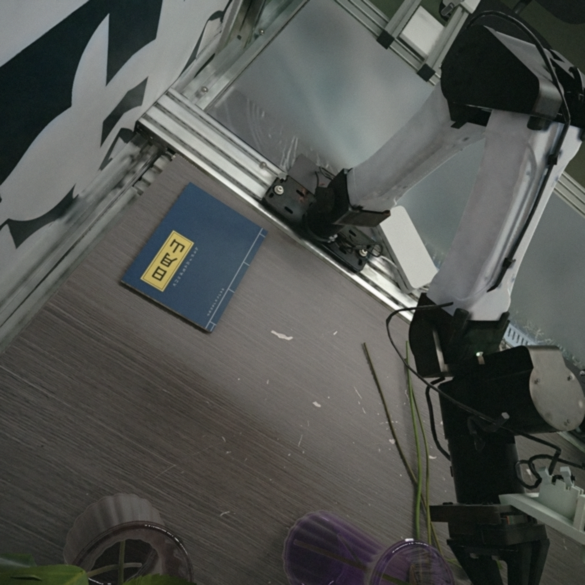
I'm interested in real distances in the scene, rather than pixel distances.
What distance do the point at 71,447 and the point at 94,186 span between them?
14.49 inches

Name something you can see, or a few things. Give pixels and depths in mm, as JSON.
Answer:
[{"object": "dark blue book", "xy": [194, 287], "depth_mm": 642}]

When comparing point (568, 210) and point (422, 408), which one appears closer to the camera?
point (422, 408)

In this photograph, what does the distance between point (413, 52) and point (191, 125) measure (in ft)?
1.872

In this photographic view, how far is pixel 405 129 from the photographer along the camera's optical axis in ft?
1.693

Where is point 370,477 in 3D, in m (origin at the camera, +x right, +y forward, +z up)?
(0.114, 0.671, -0.270)

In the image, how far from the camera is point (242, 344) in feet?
2.148

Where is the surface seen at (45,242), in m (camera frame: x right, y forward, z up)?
(-0.339, 0.632, 0.068)

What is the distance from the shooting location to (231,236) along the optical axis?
0.687 metres

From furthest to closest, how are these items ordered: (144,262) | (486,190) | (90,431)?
(144,262), (90,431), (486,190)

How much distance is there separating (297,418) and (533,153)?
0.448 meters

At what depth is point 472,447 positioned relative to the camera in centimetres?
40.7

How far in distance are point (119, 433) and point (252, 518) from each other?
0.201m

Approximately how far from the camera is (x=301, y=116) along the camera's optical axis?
32.41 inches

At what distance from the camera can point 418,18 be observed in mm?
1014

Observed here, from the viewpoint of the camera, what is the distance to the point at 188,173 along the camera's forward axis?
0.701m

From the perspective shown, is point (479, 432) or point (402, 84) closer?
point (479, 432)

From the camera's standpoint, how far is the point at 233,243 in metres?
0.686
